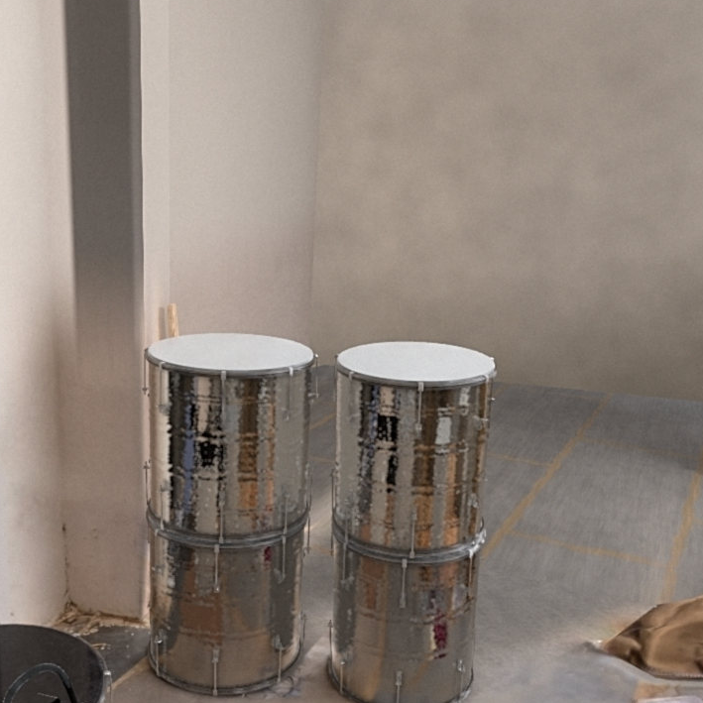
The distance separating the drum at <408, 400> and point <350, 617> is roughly 0.63 meters.
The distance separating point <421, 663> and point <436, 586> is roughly 0.22 meters.
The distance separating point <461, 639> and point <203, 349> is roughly 1.01 meters.
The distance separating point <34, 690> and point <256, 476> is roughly 0.77 meters.
